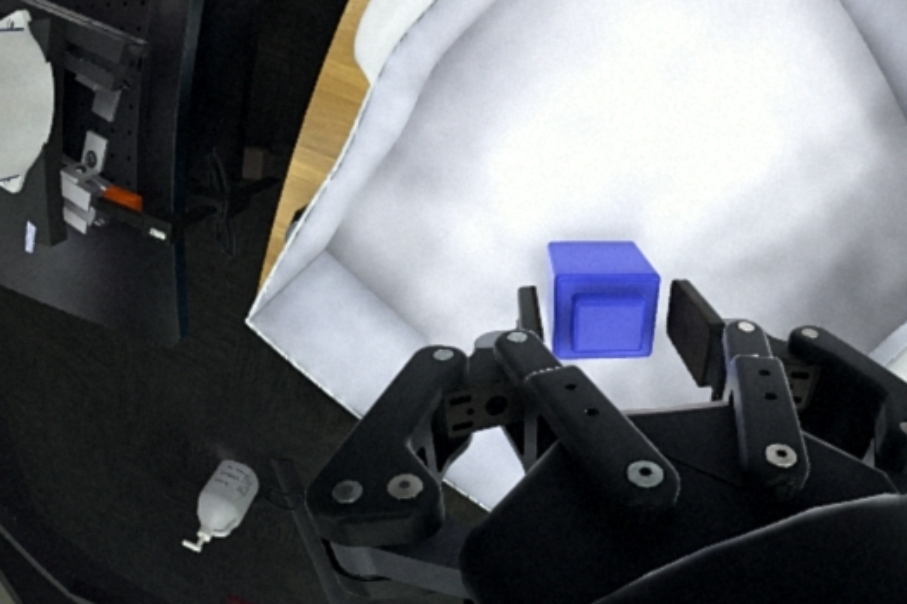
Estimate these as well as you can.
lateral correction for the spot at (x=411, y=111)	left
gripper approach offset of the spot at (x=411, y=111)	34 millimetres
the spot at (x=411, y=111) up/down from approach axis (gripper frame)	up 65 millimetres
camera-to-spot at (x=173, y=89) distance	379 millimetres
